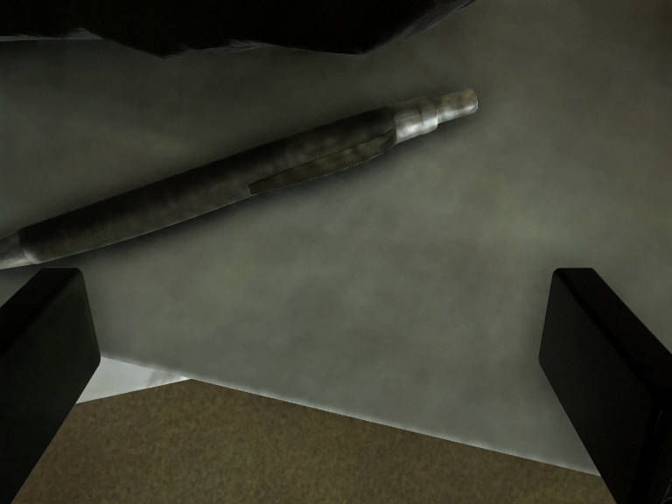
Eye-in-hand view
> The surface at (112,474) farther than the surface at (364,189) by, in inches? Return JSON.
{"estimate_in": 25.1}
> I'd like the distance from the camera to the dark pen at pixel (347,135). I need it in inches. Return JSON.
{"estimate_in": 5.3}
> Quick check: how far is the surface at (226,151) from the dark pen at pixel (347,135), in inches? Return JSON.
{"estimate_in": 1.3}
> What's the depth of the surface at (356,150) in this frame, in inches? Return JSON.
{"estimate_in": 5.3}
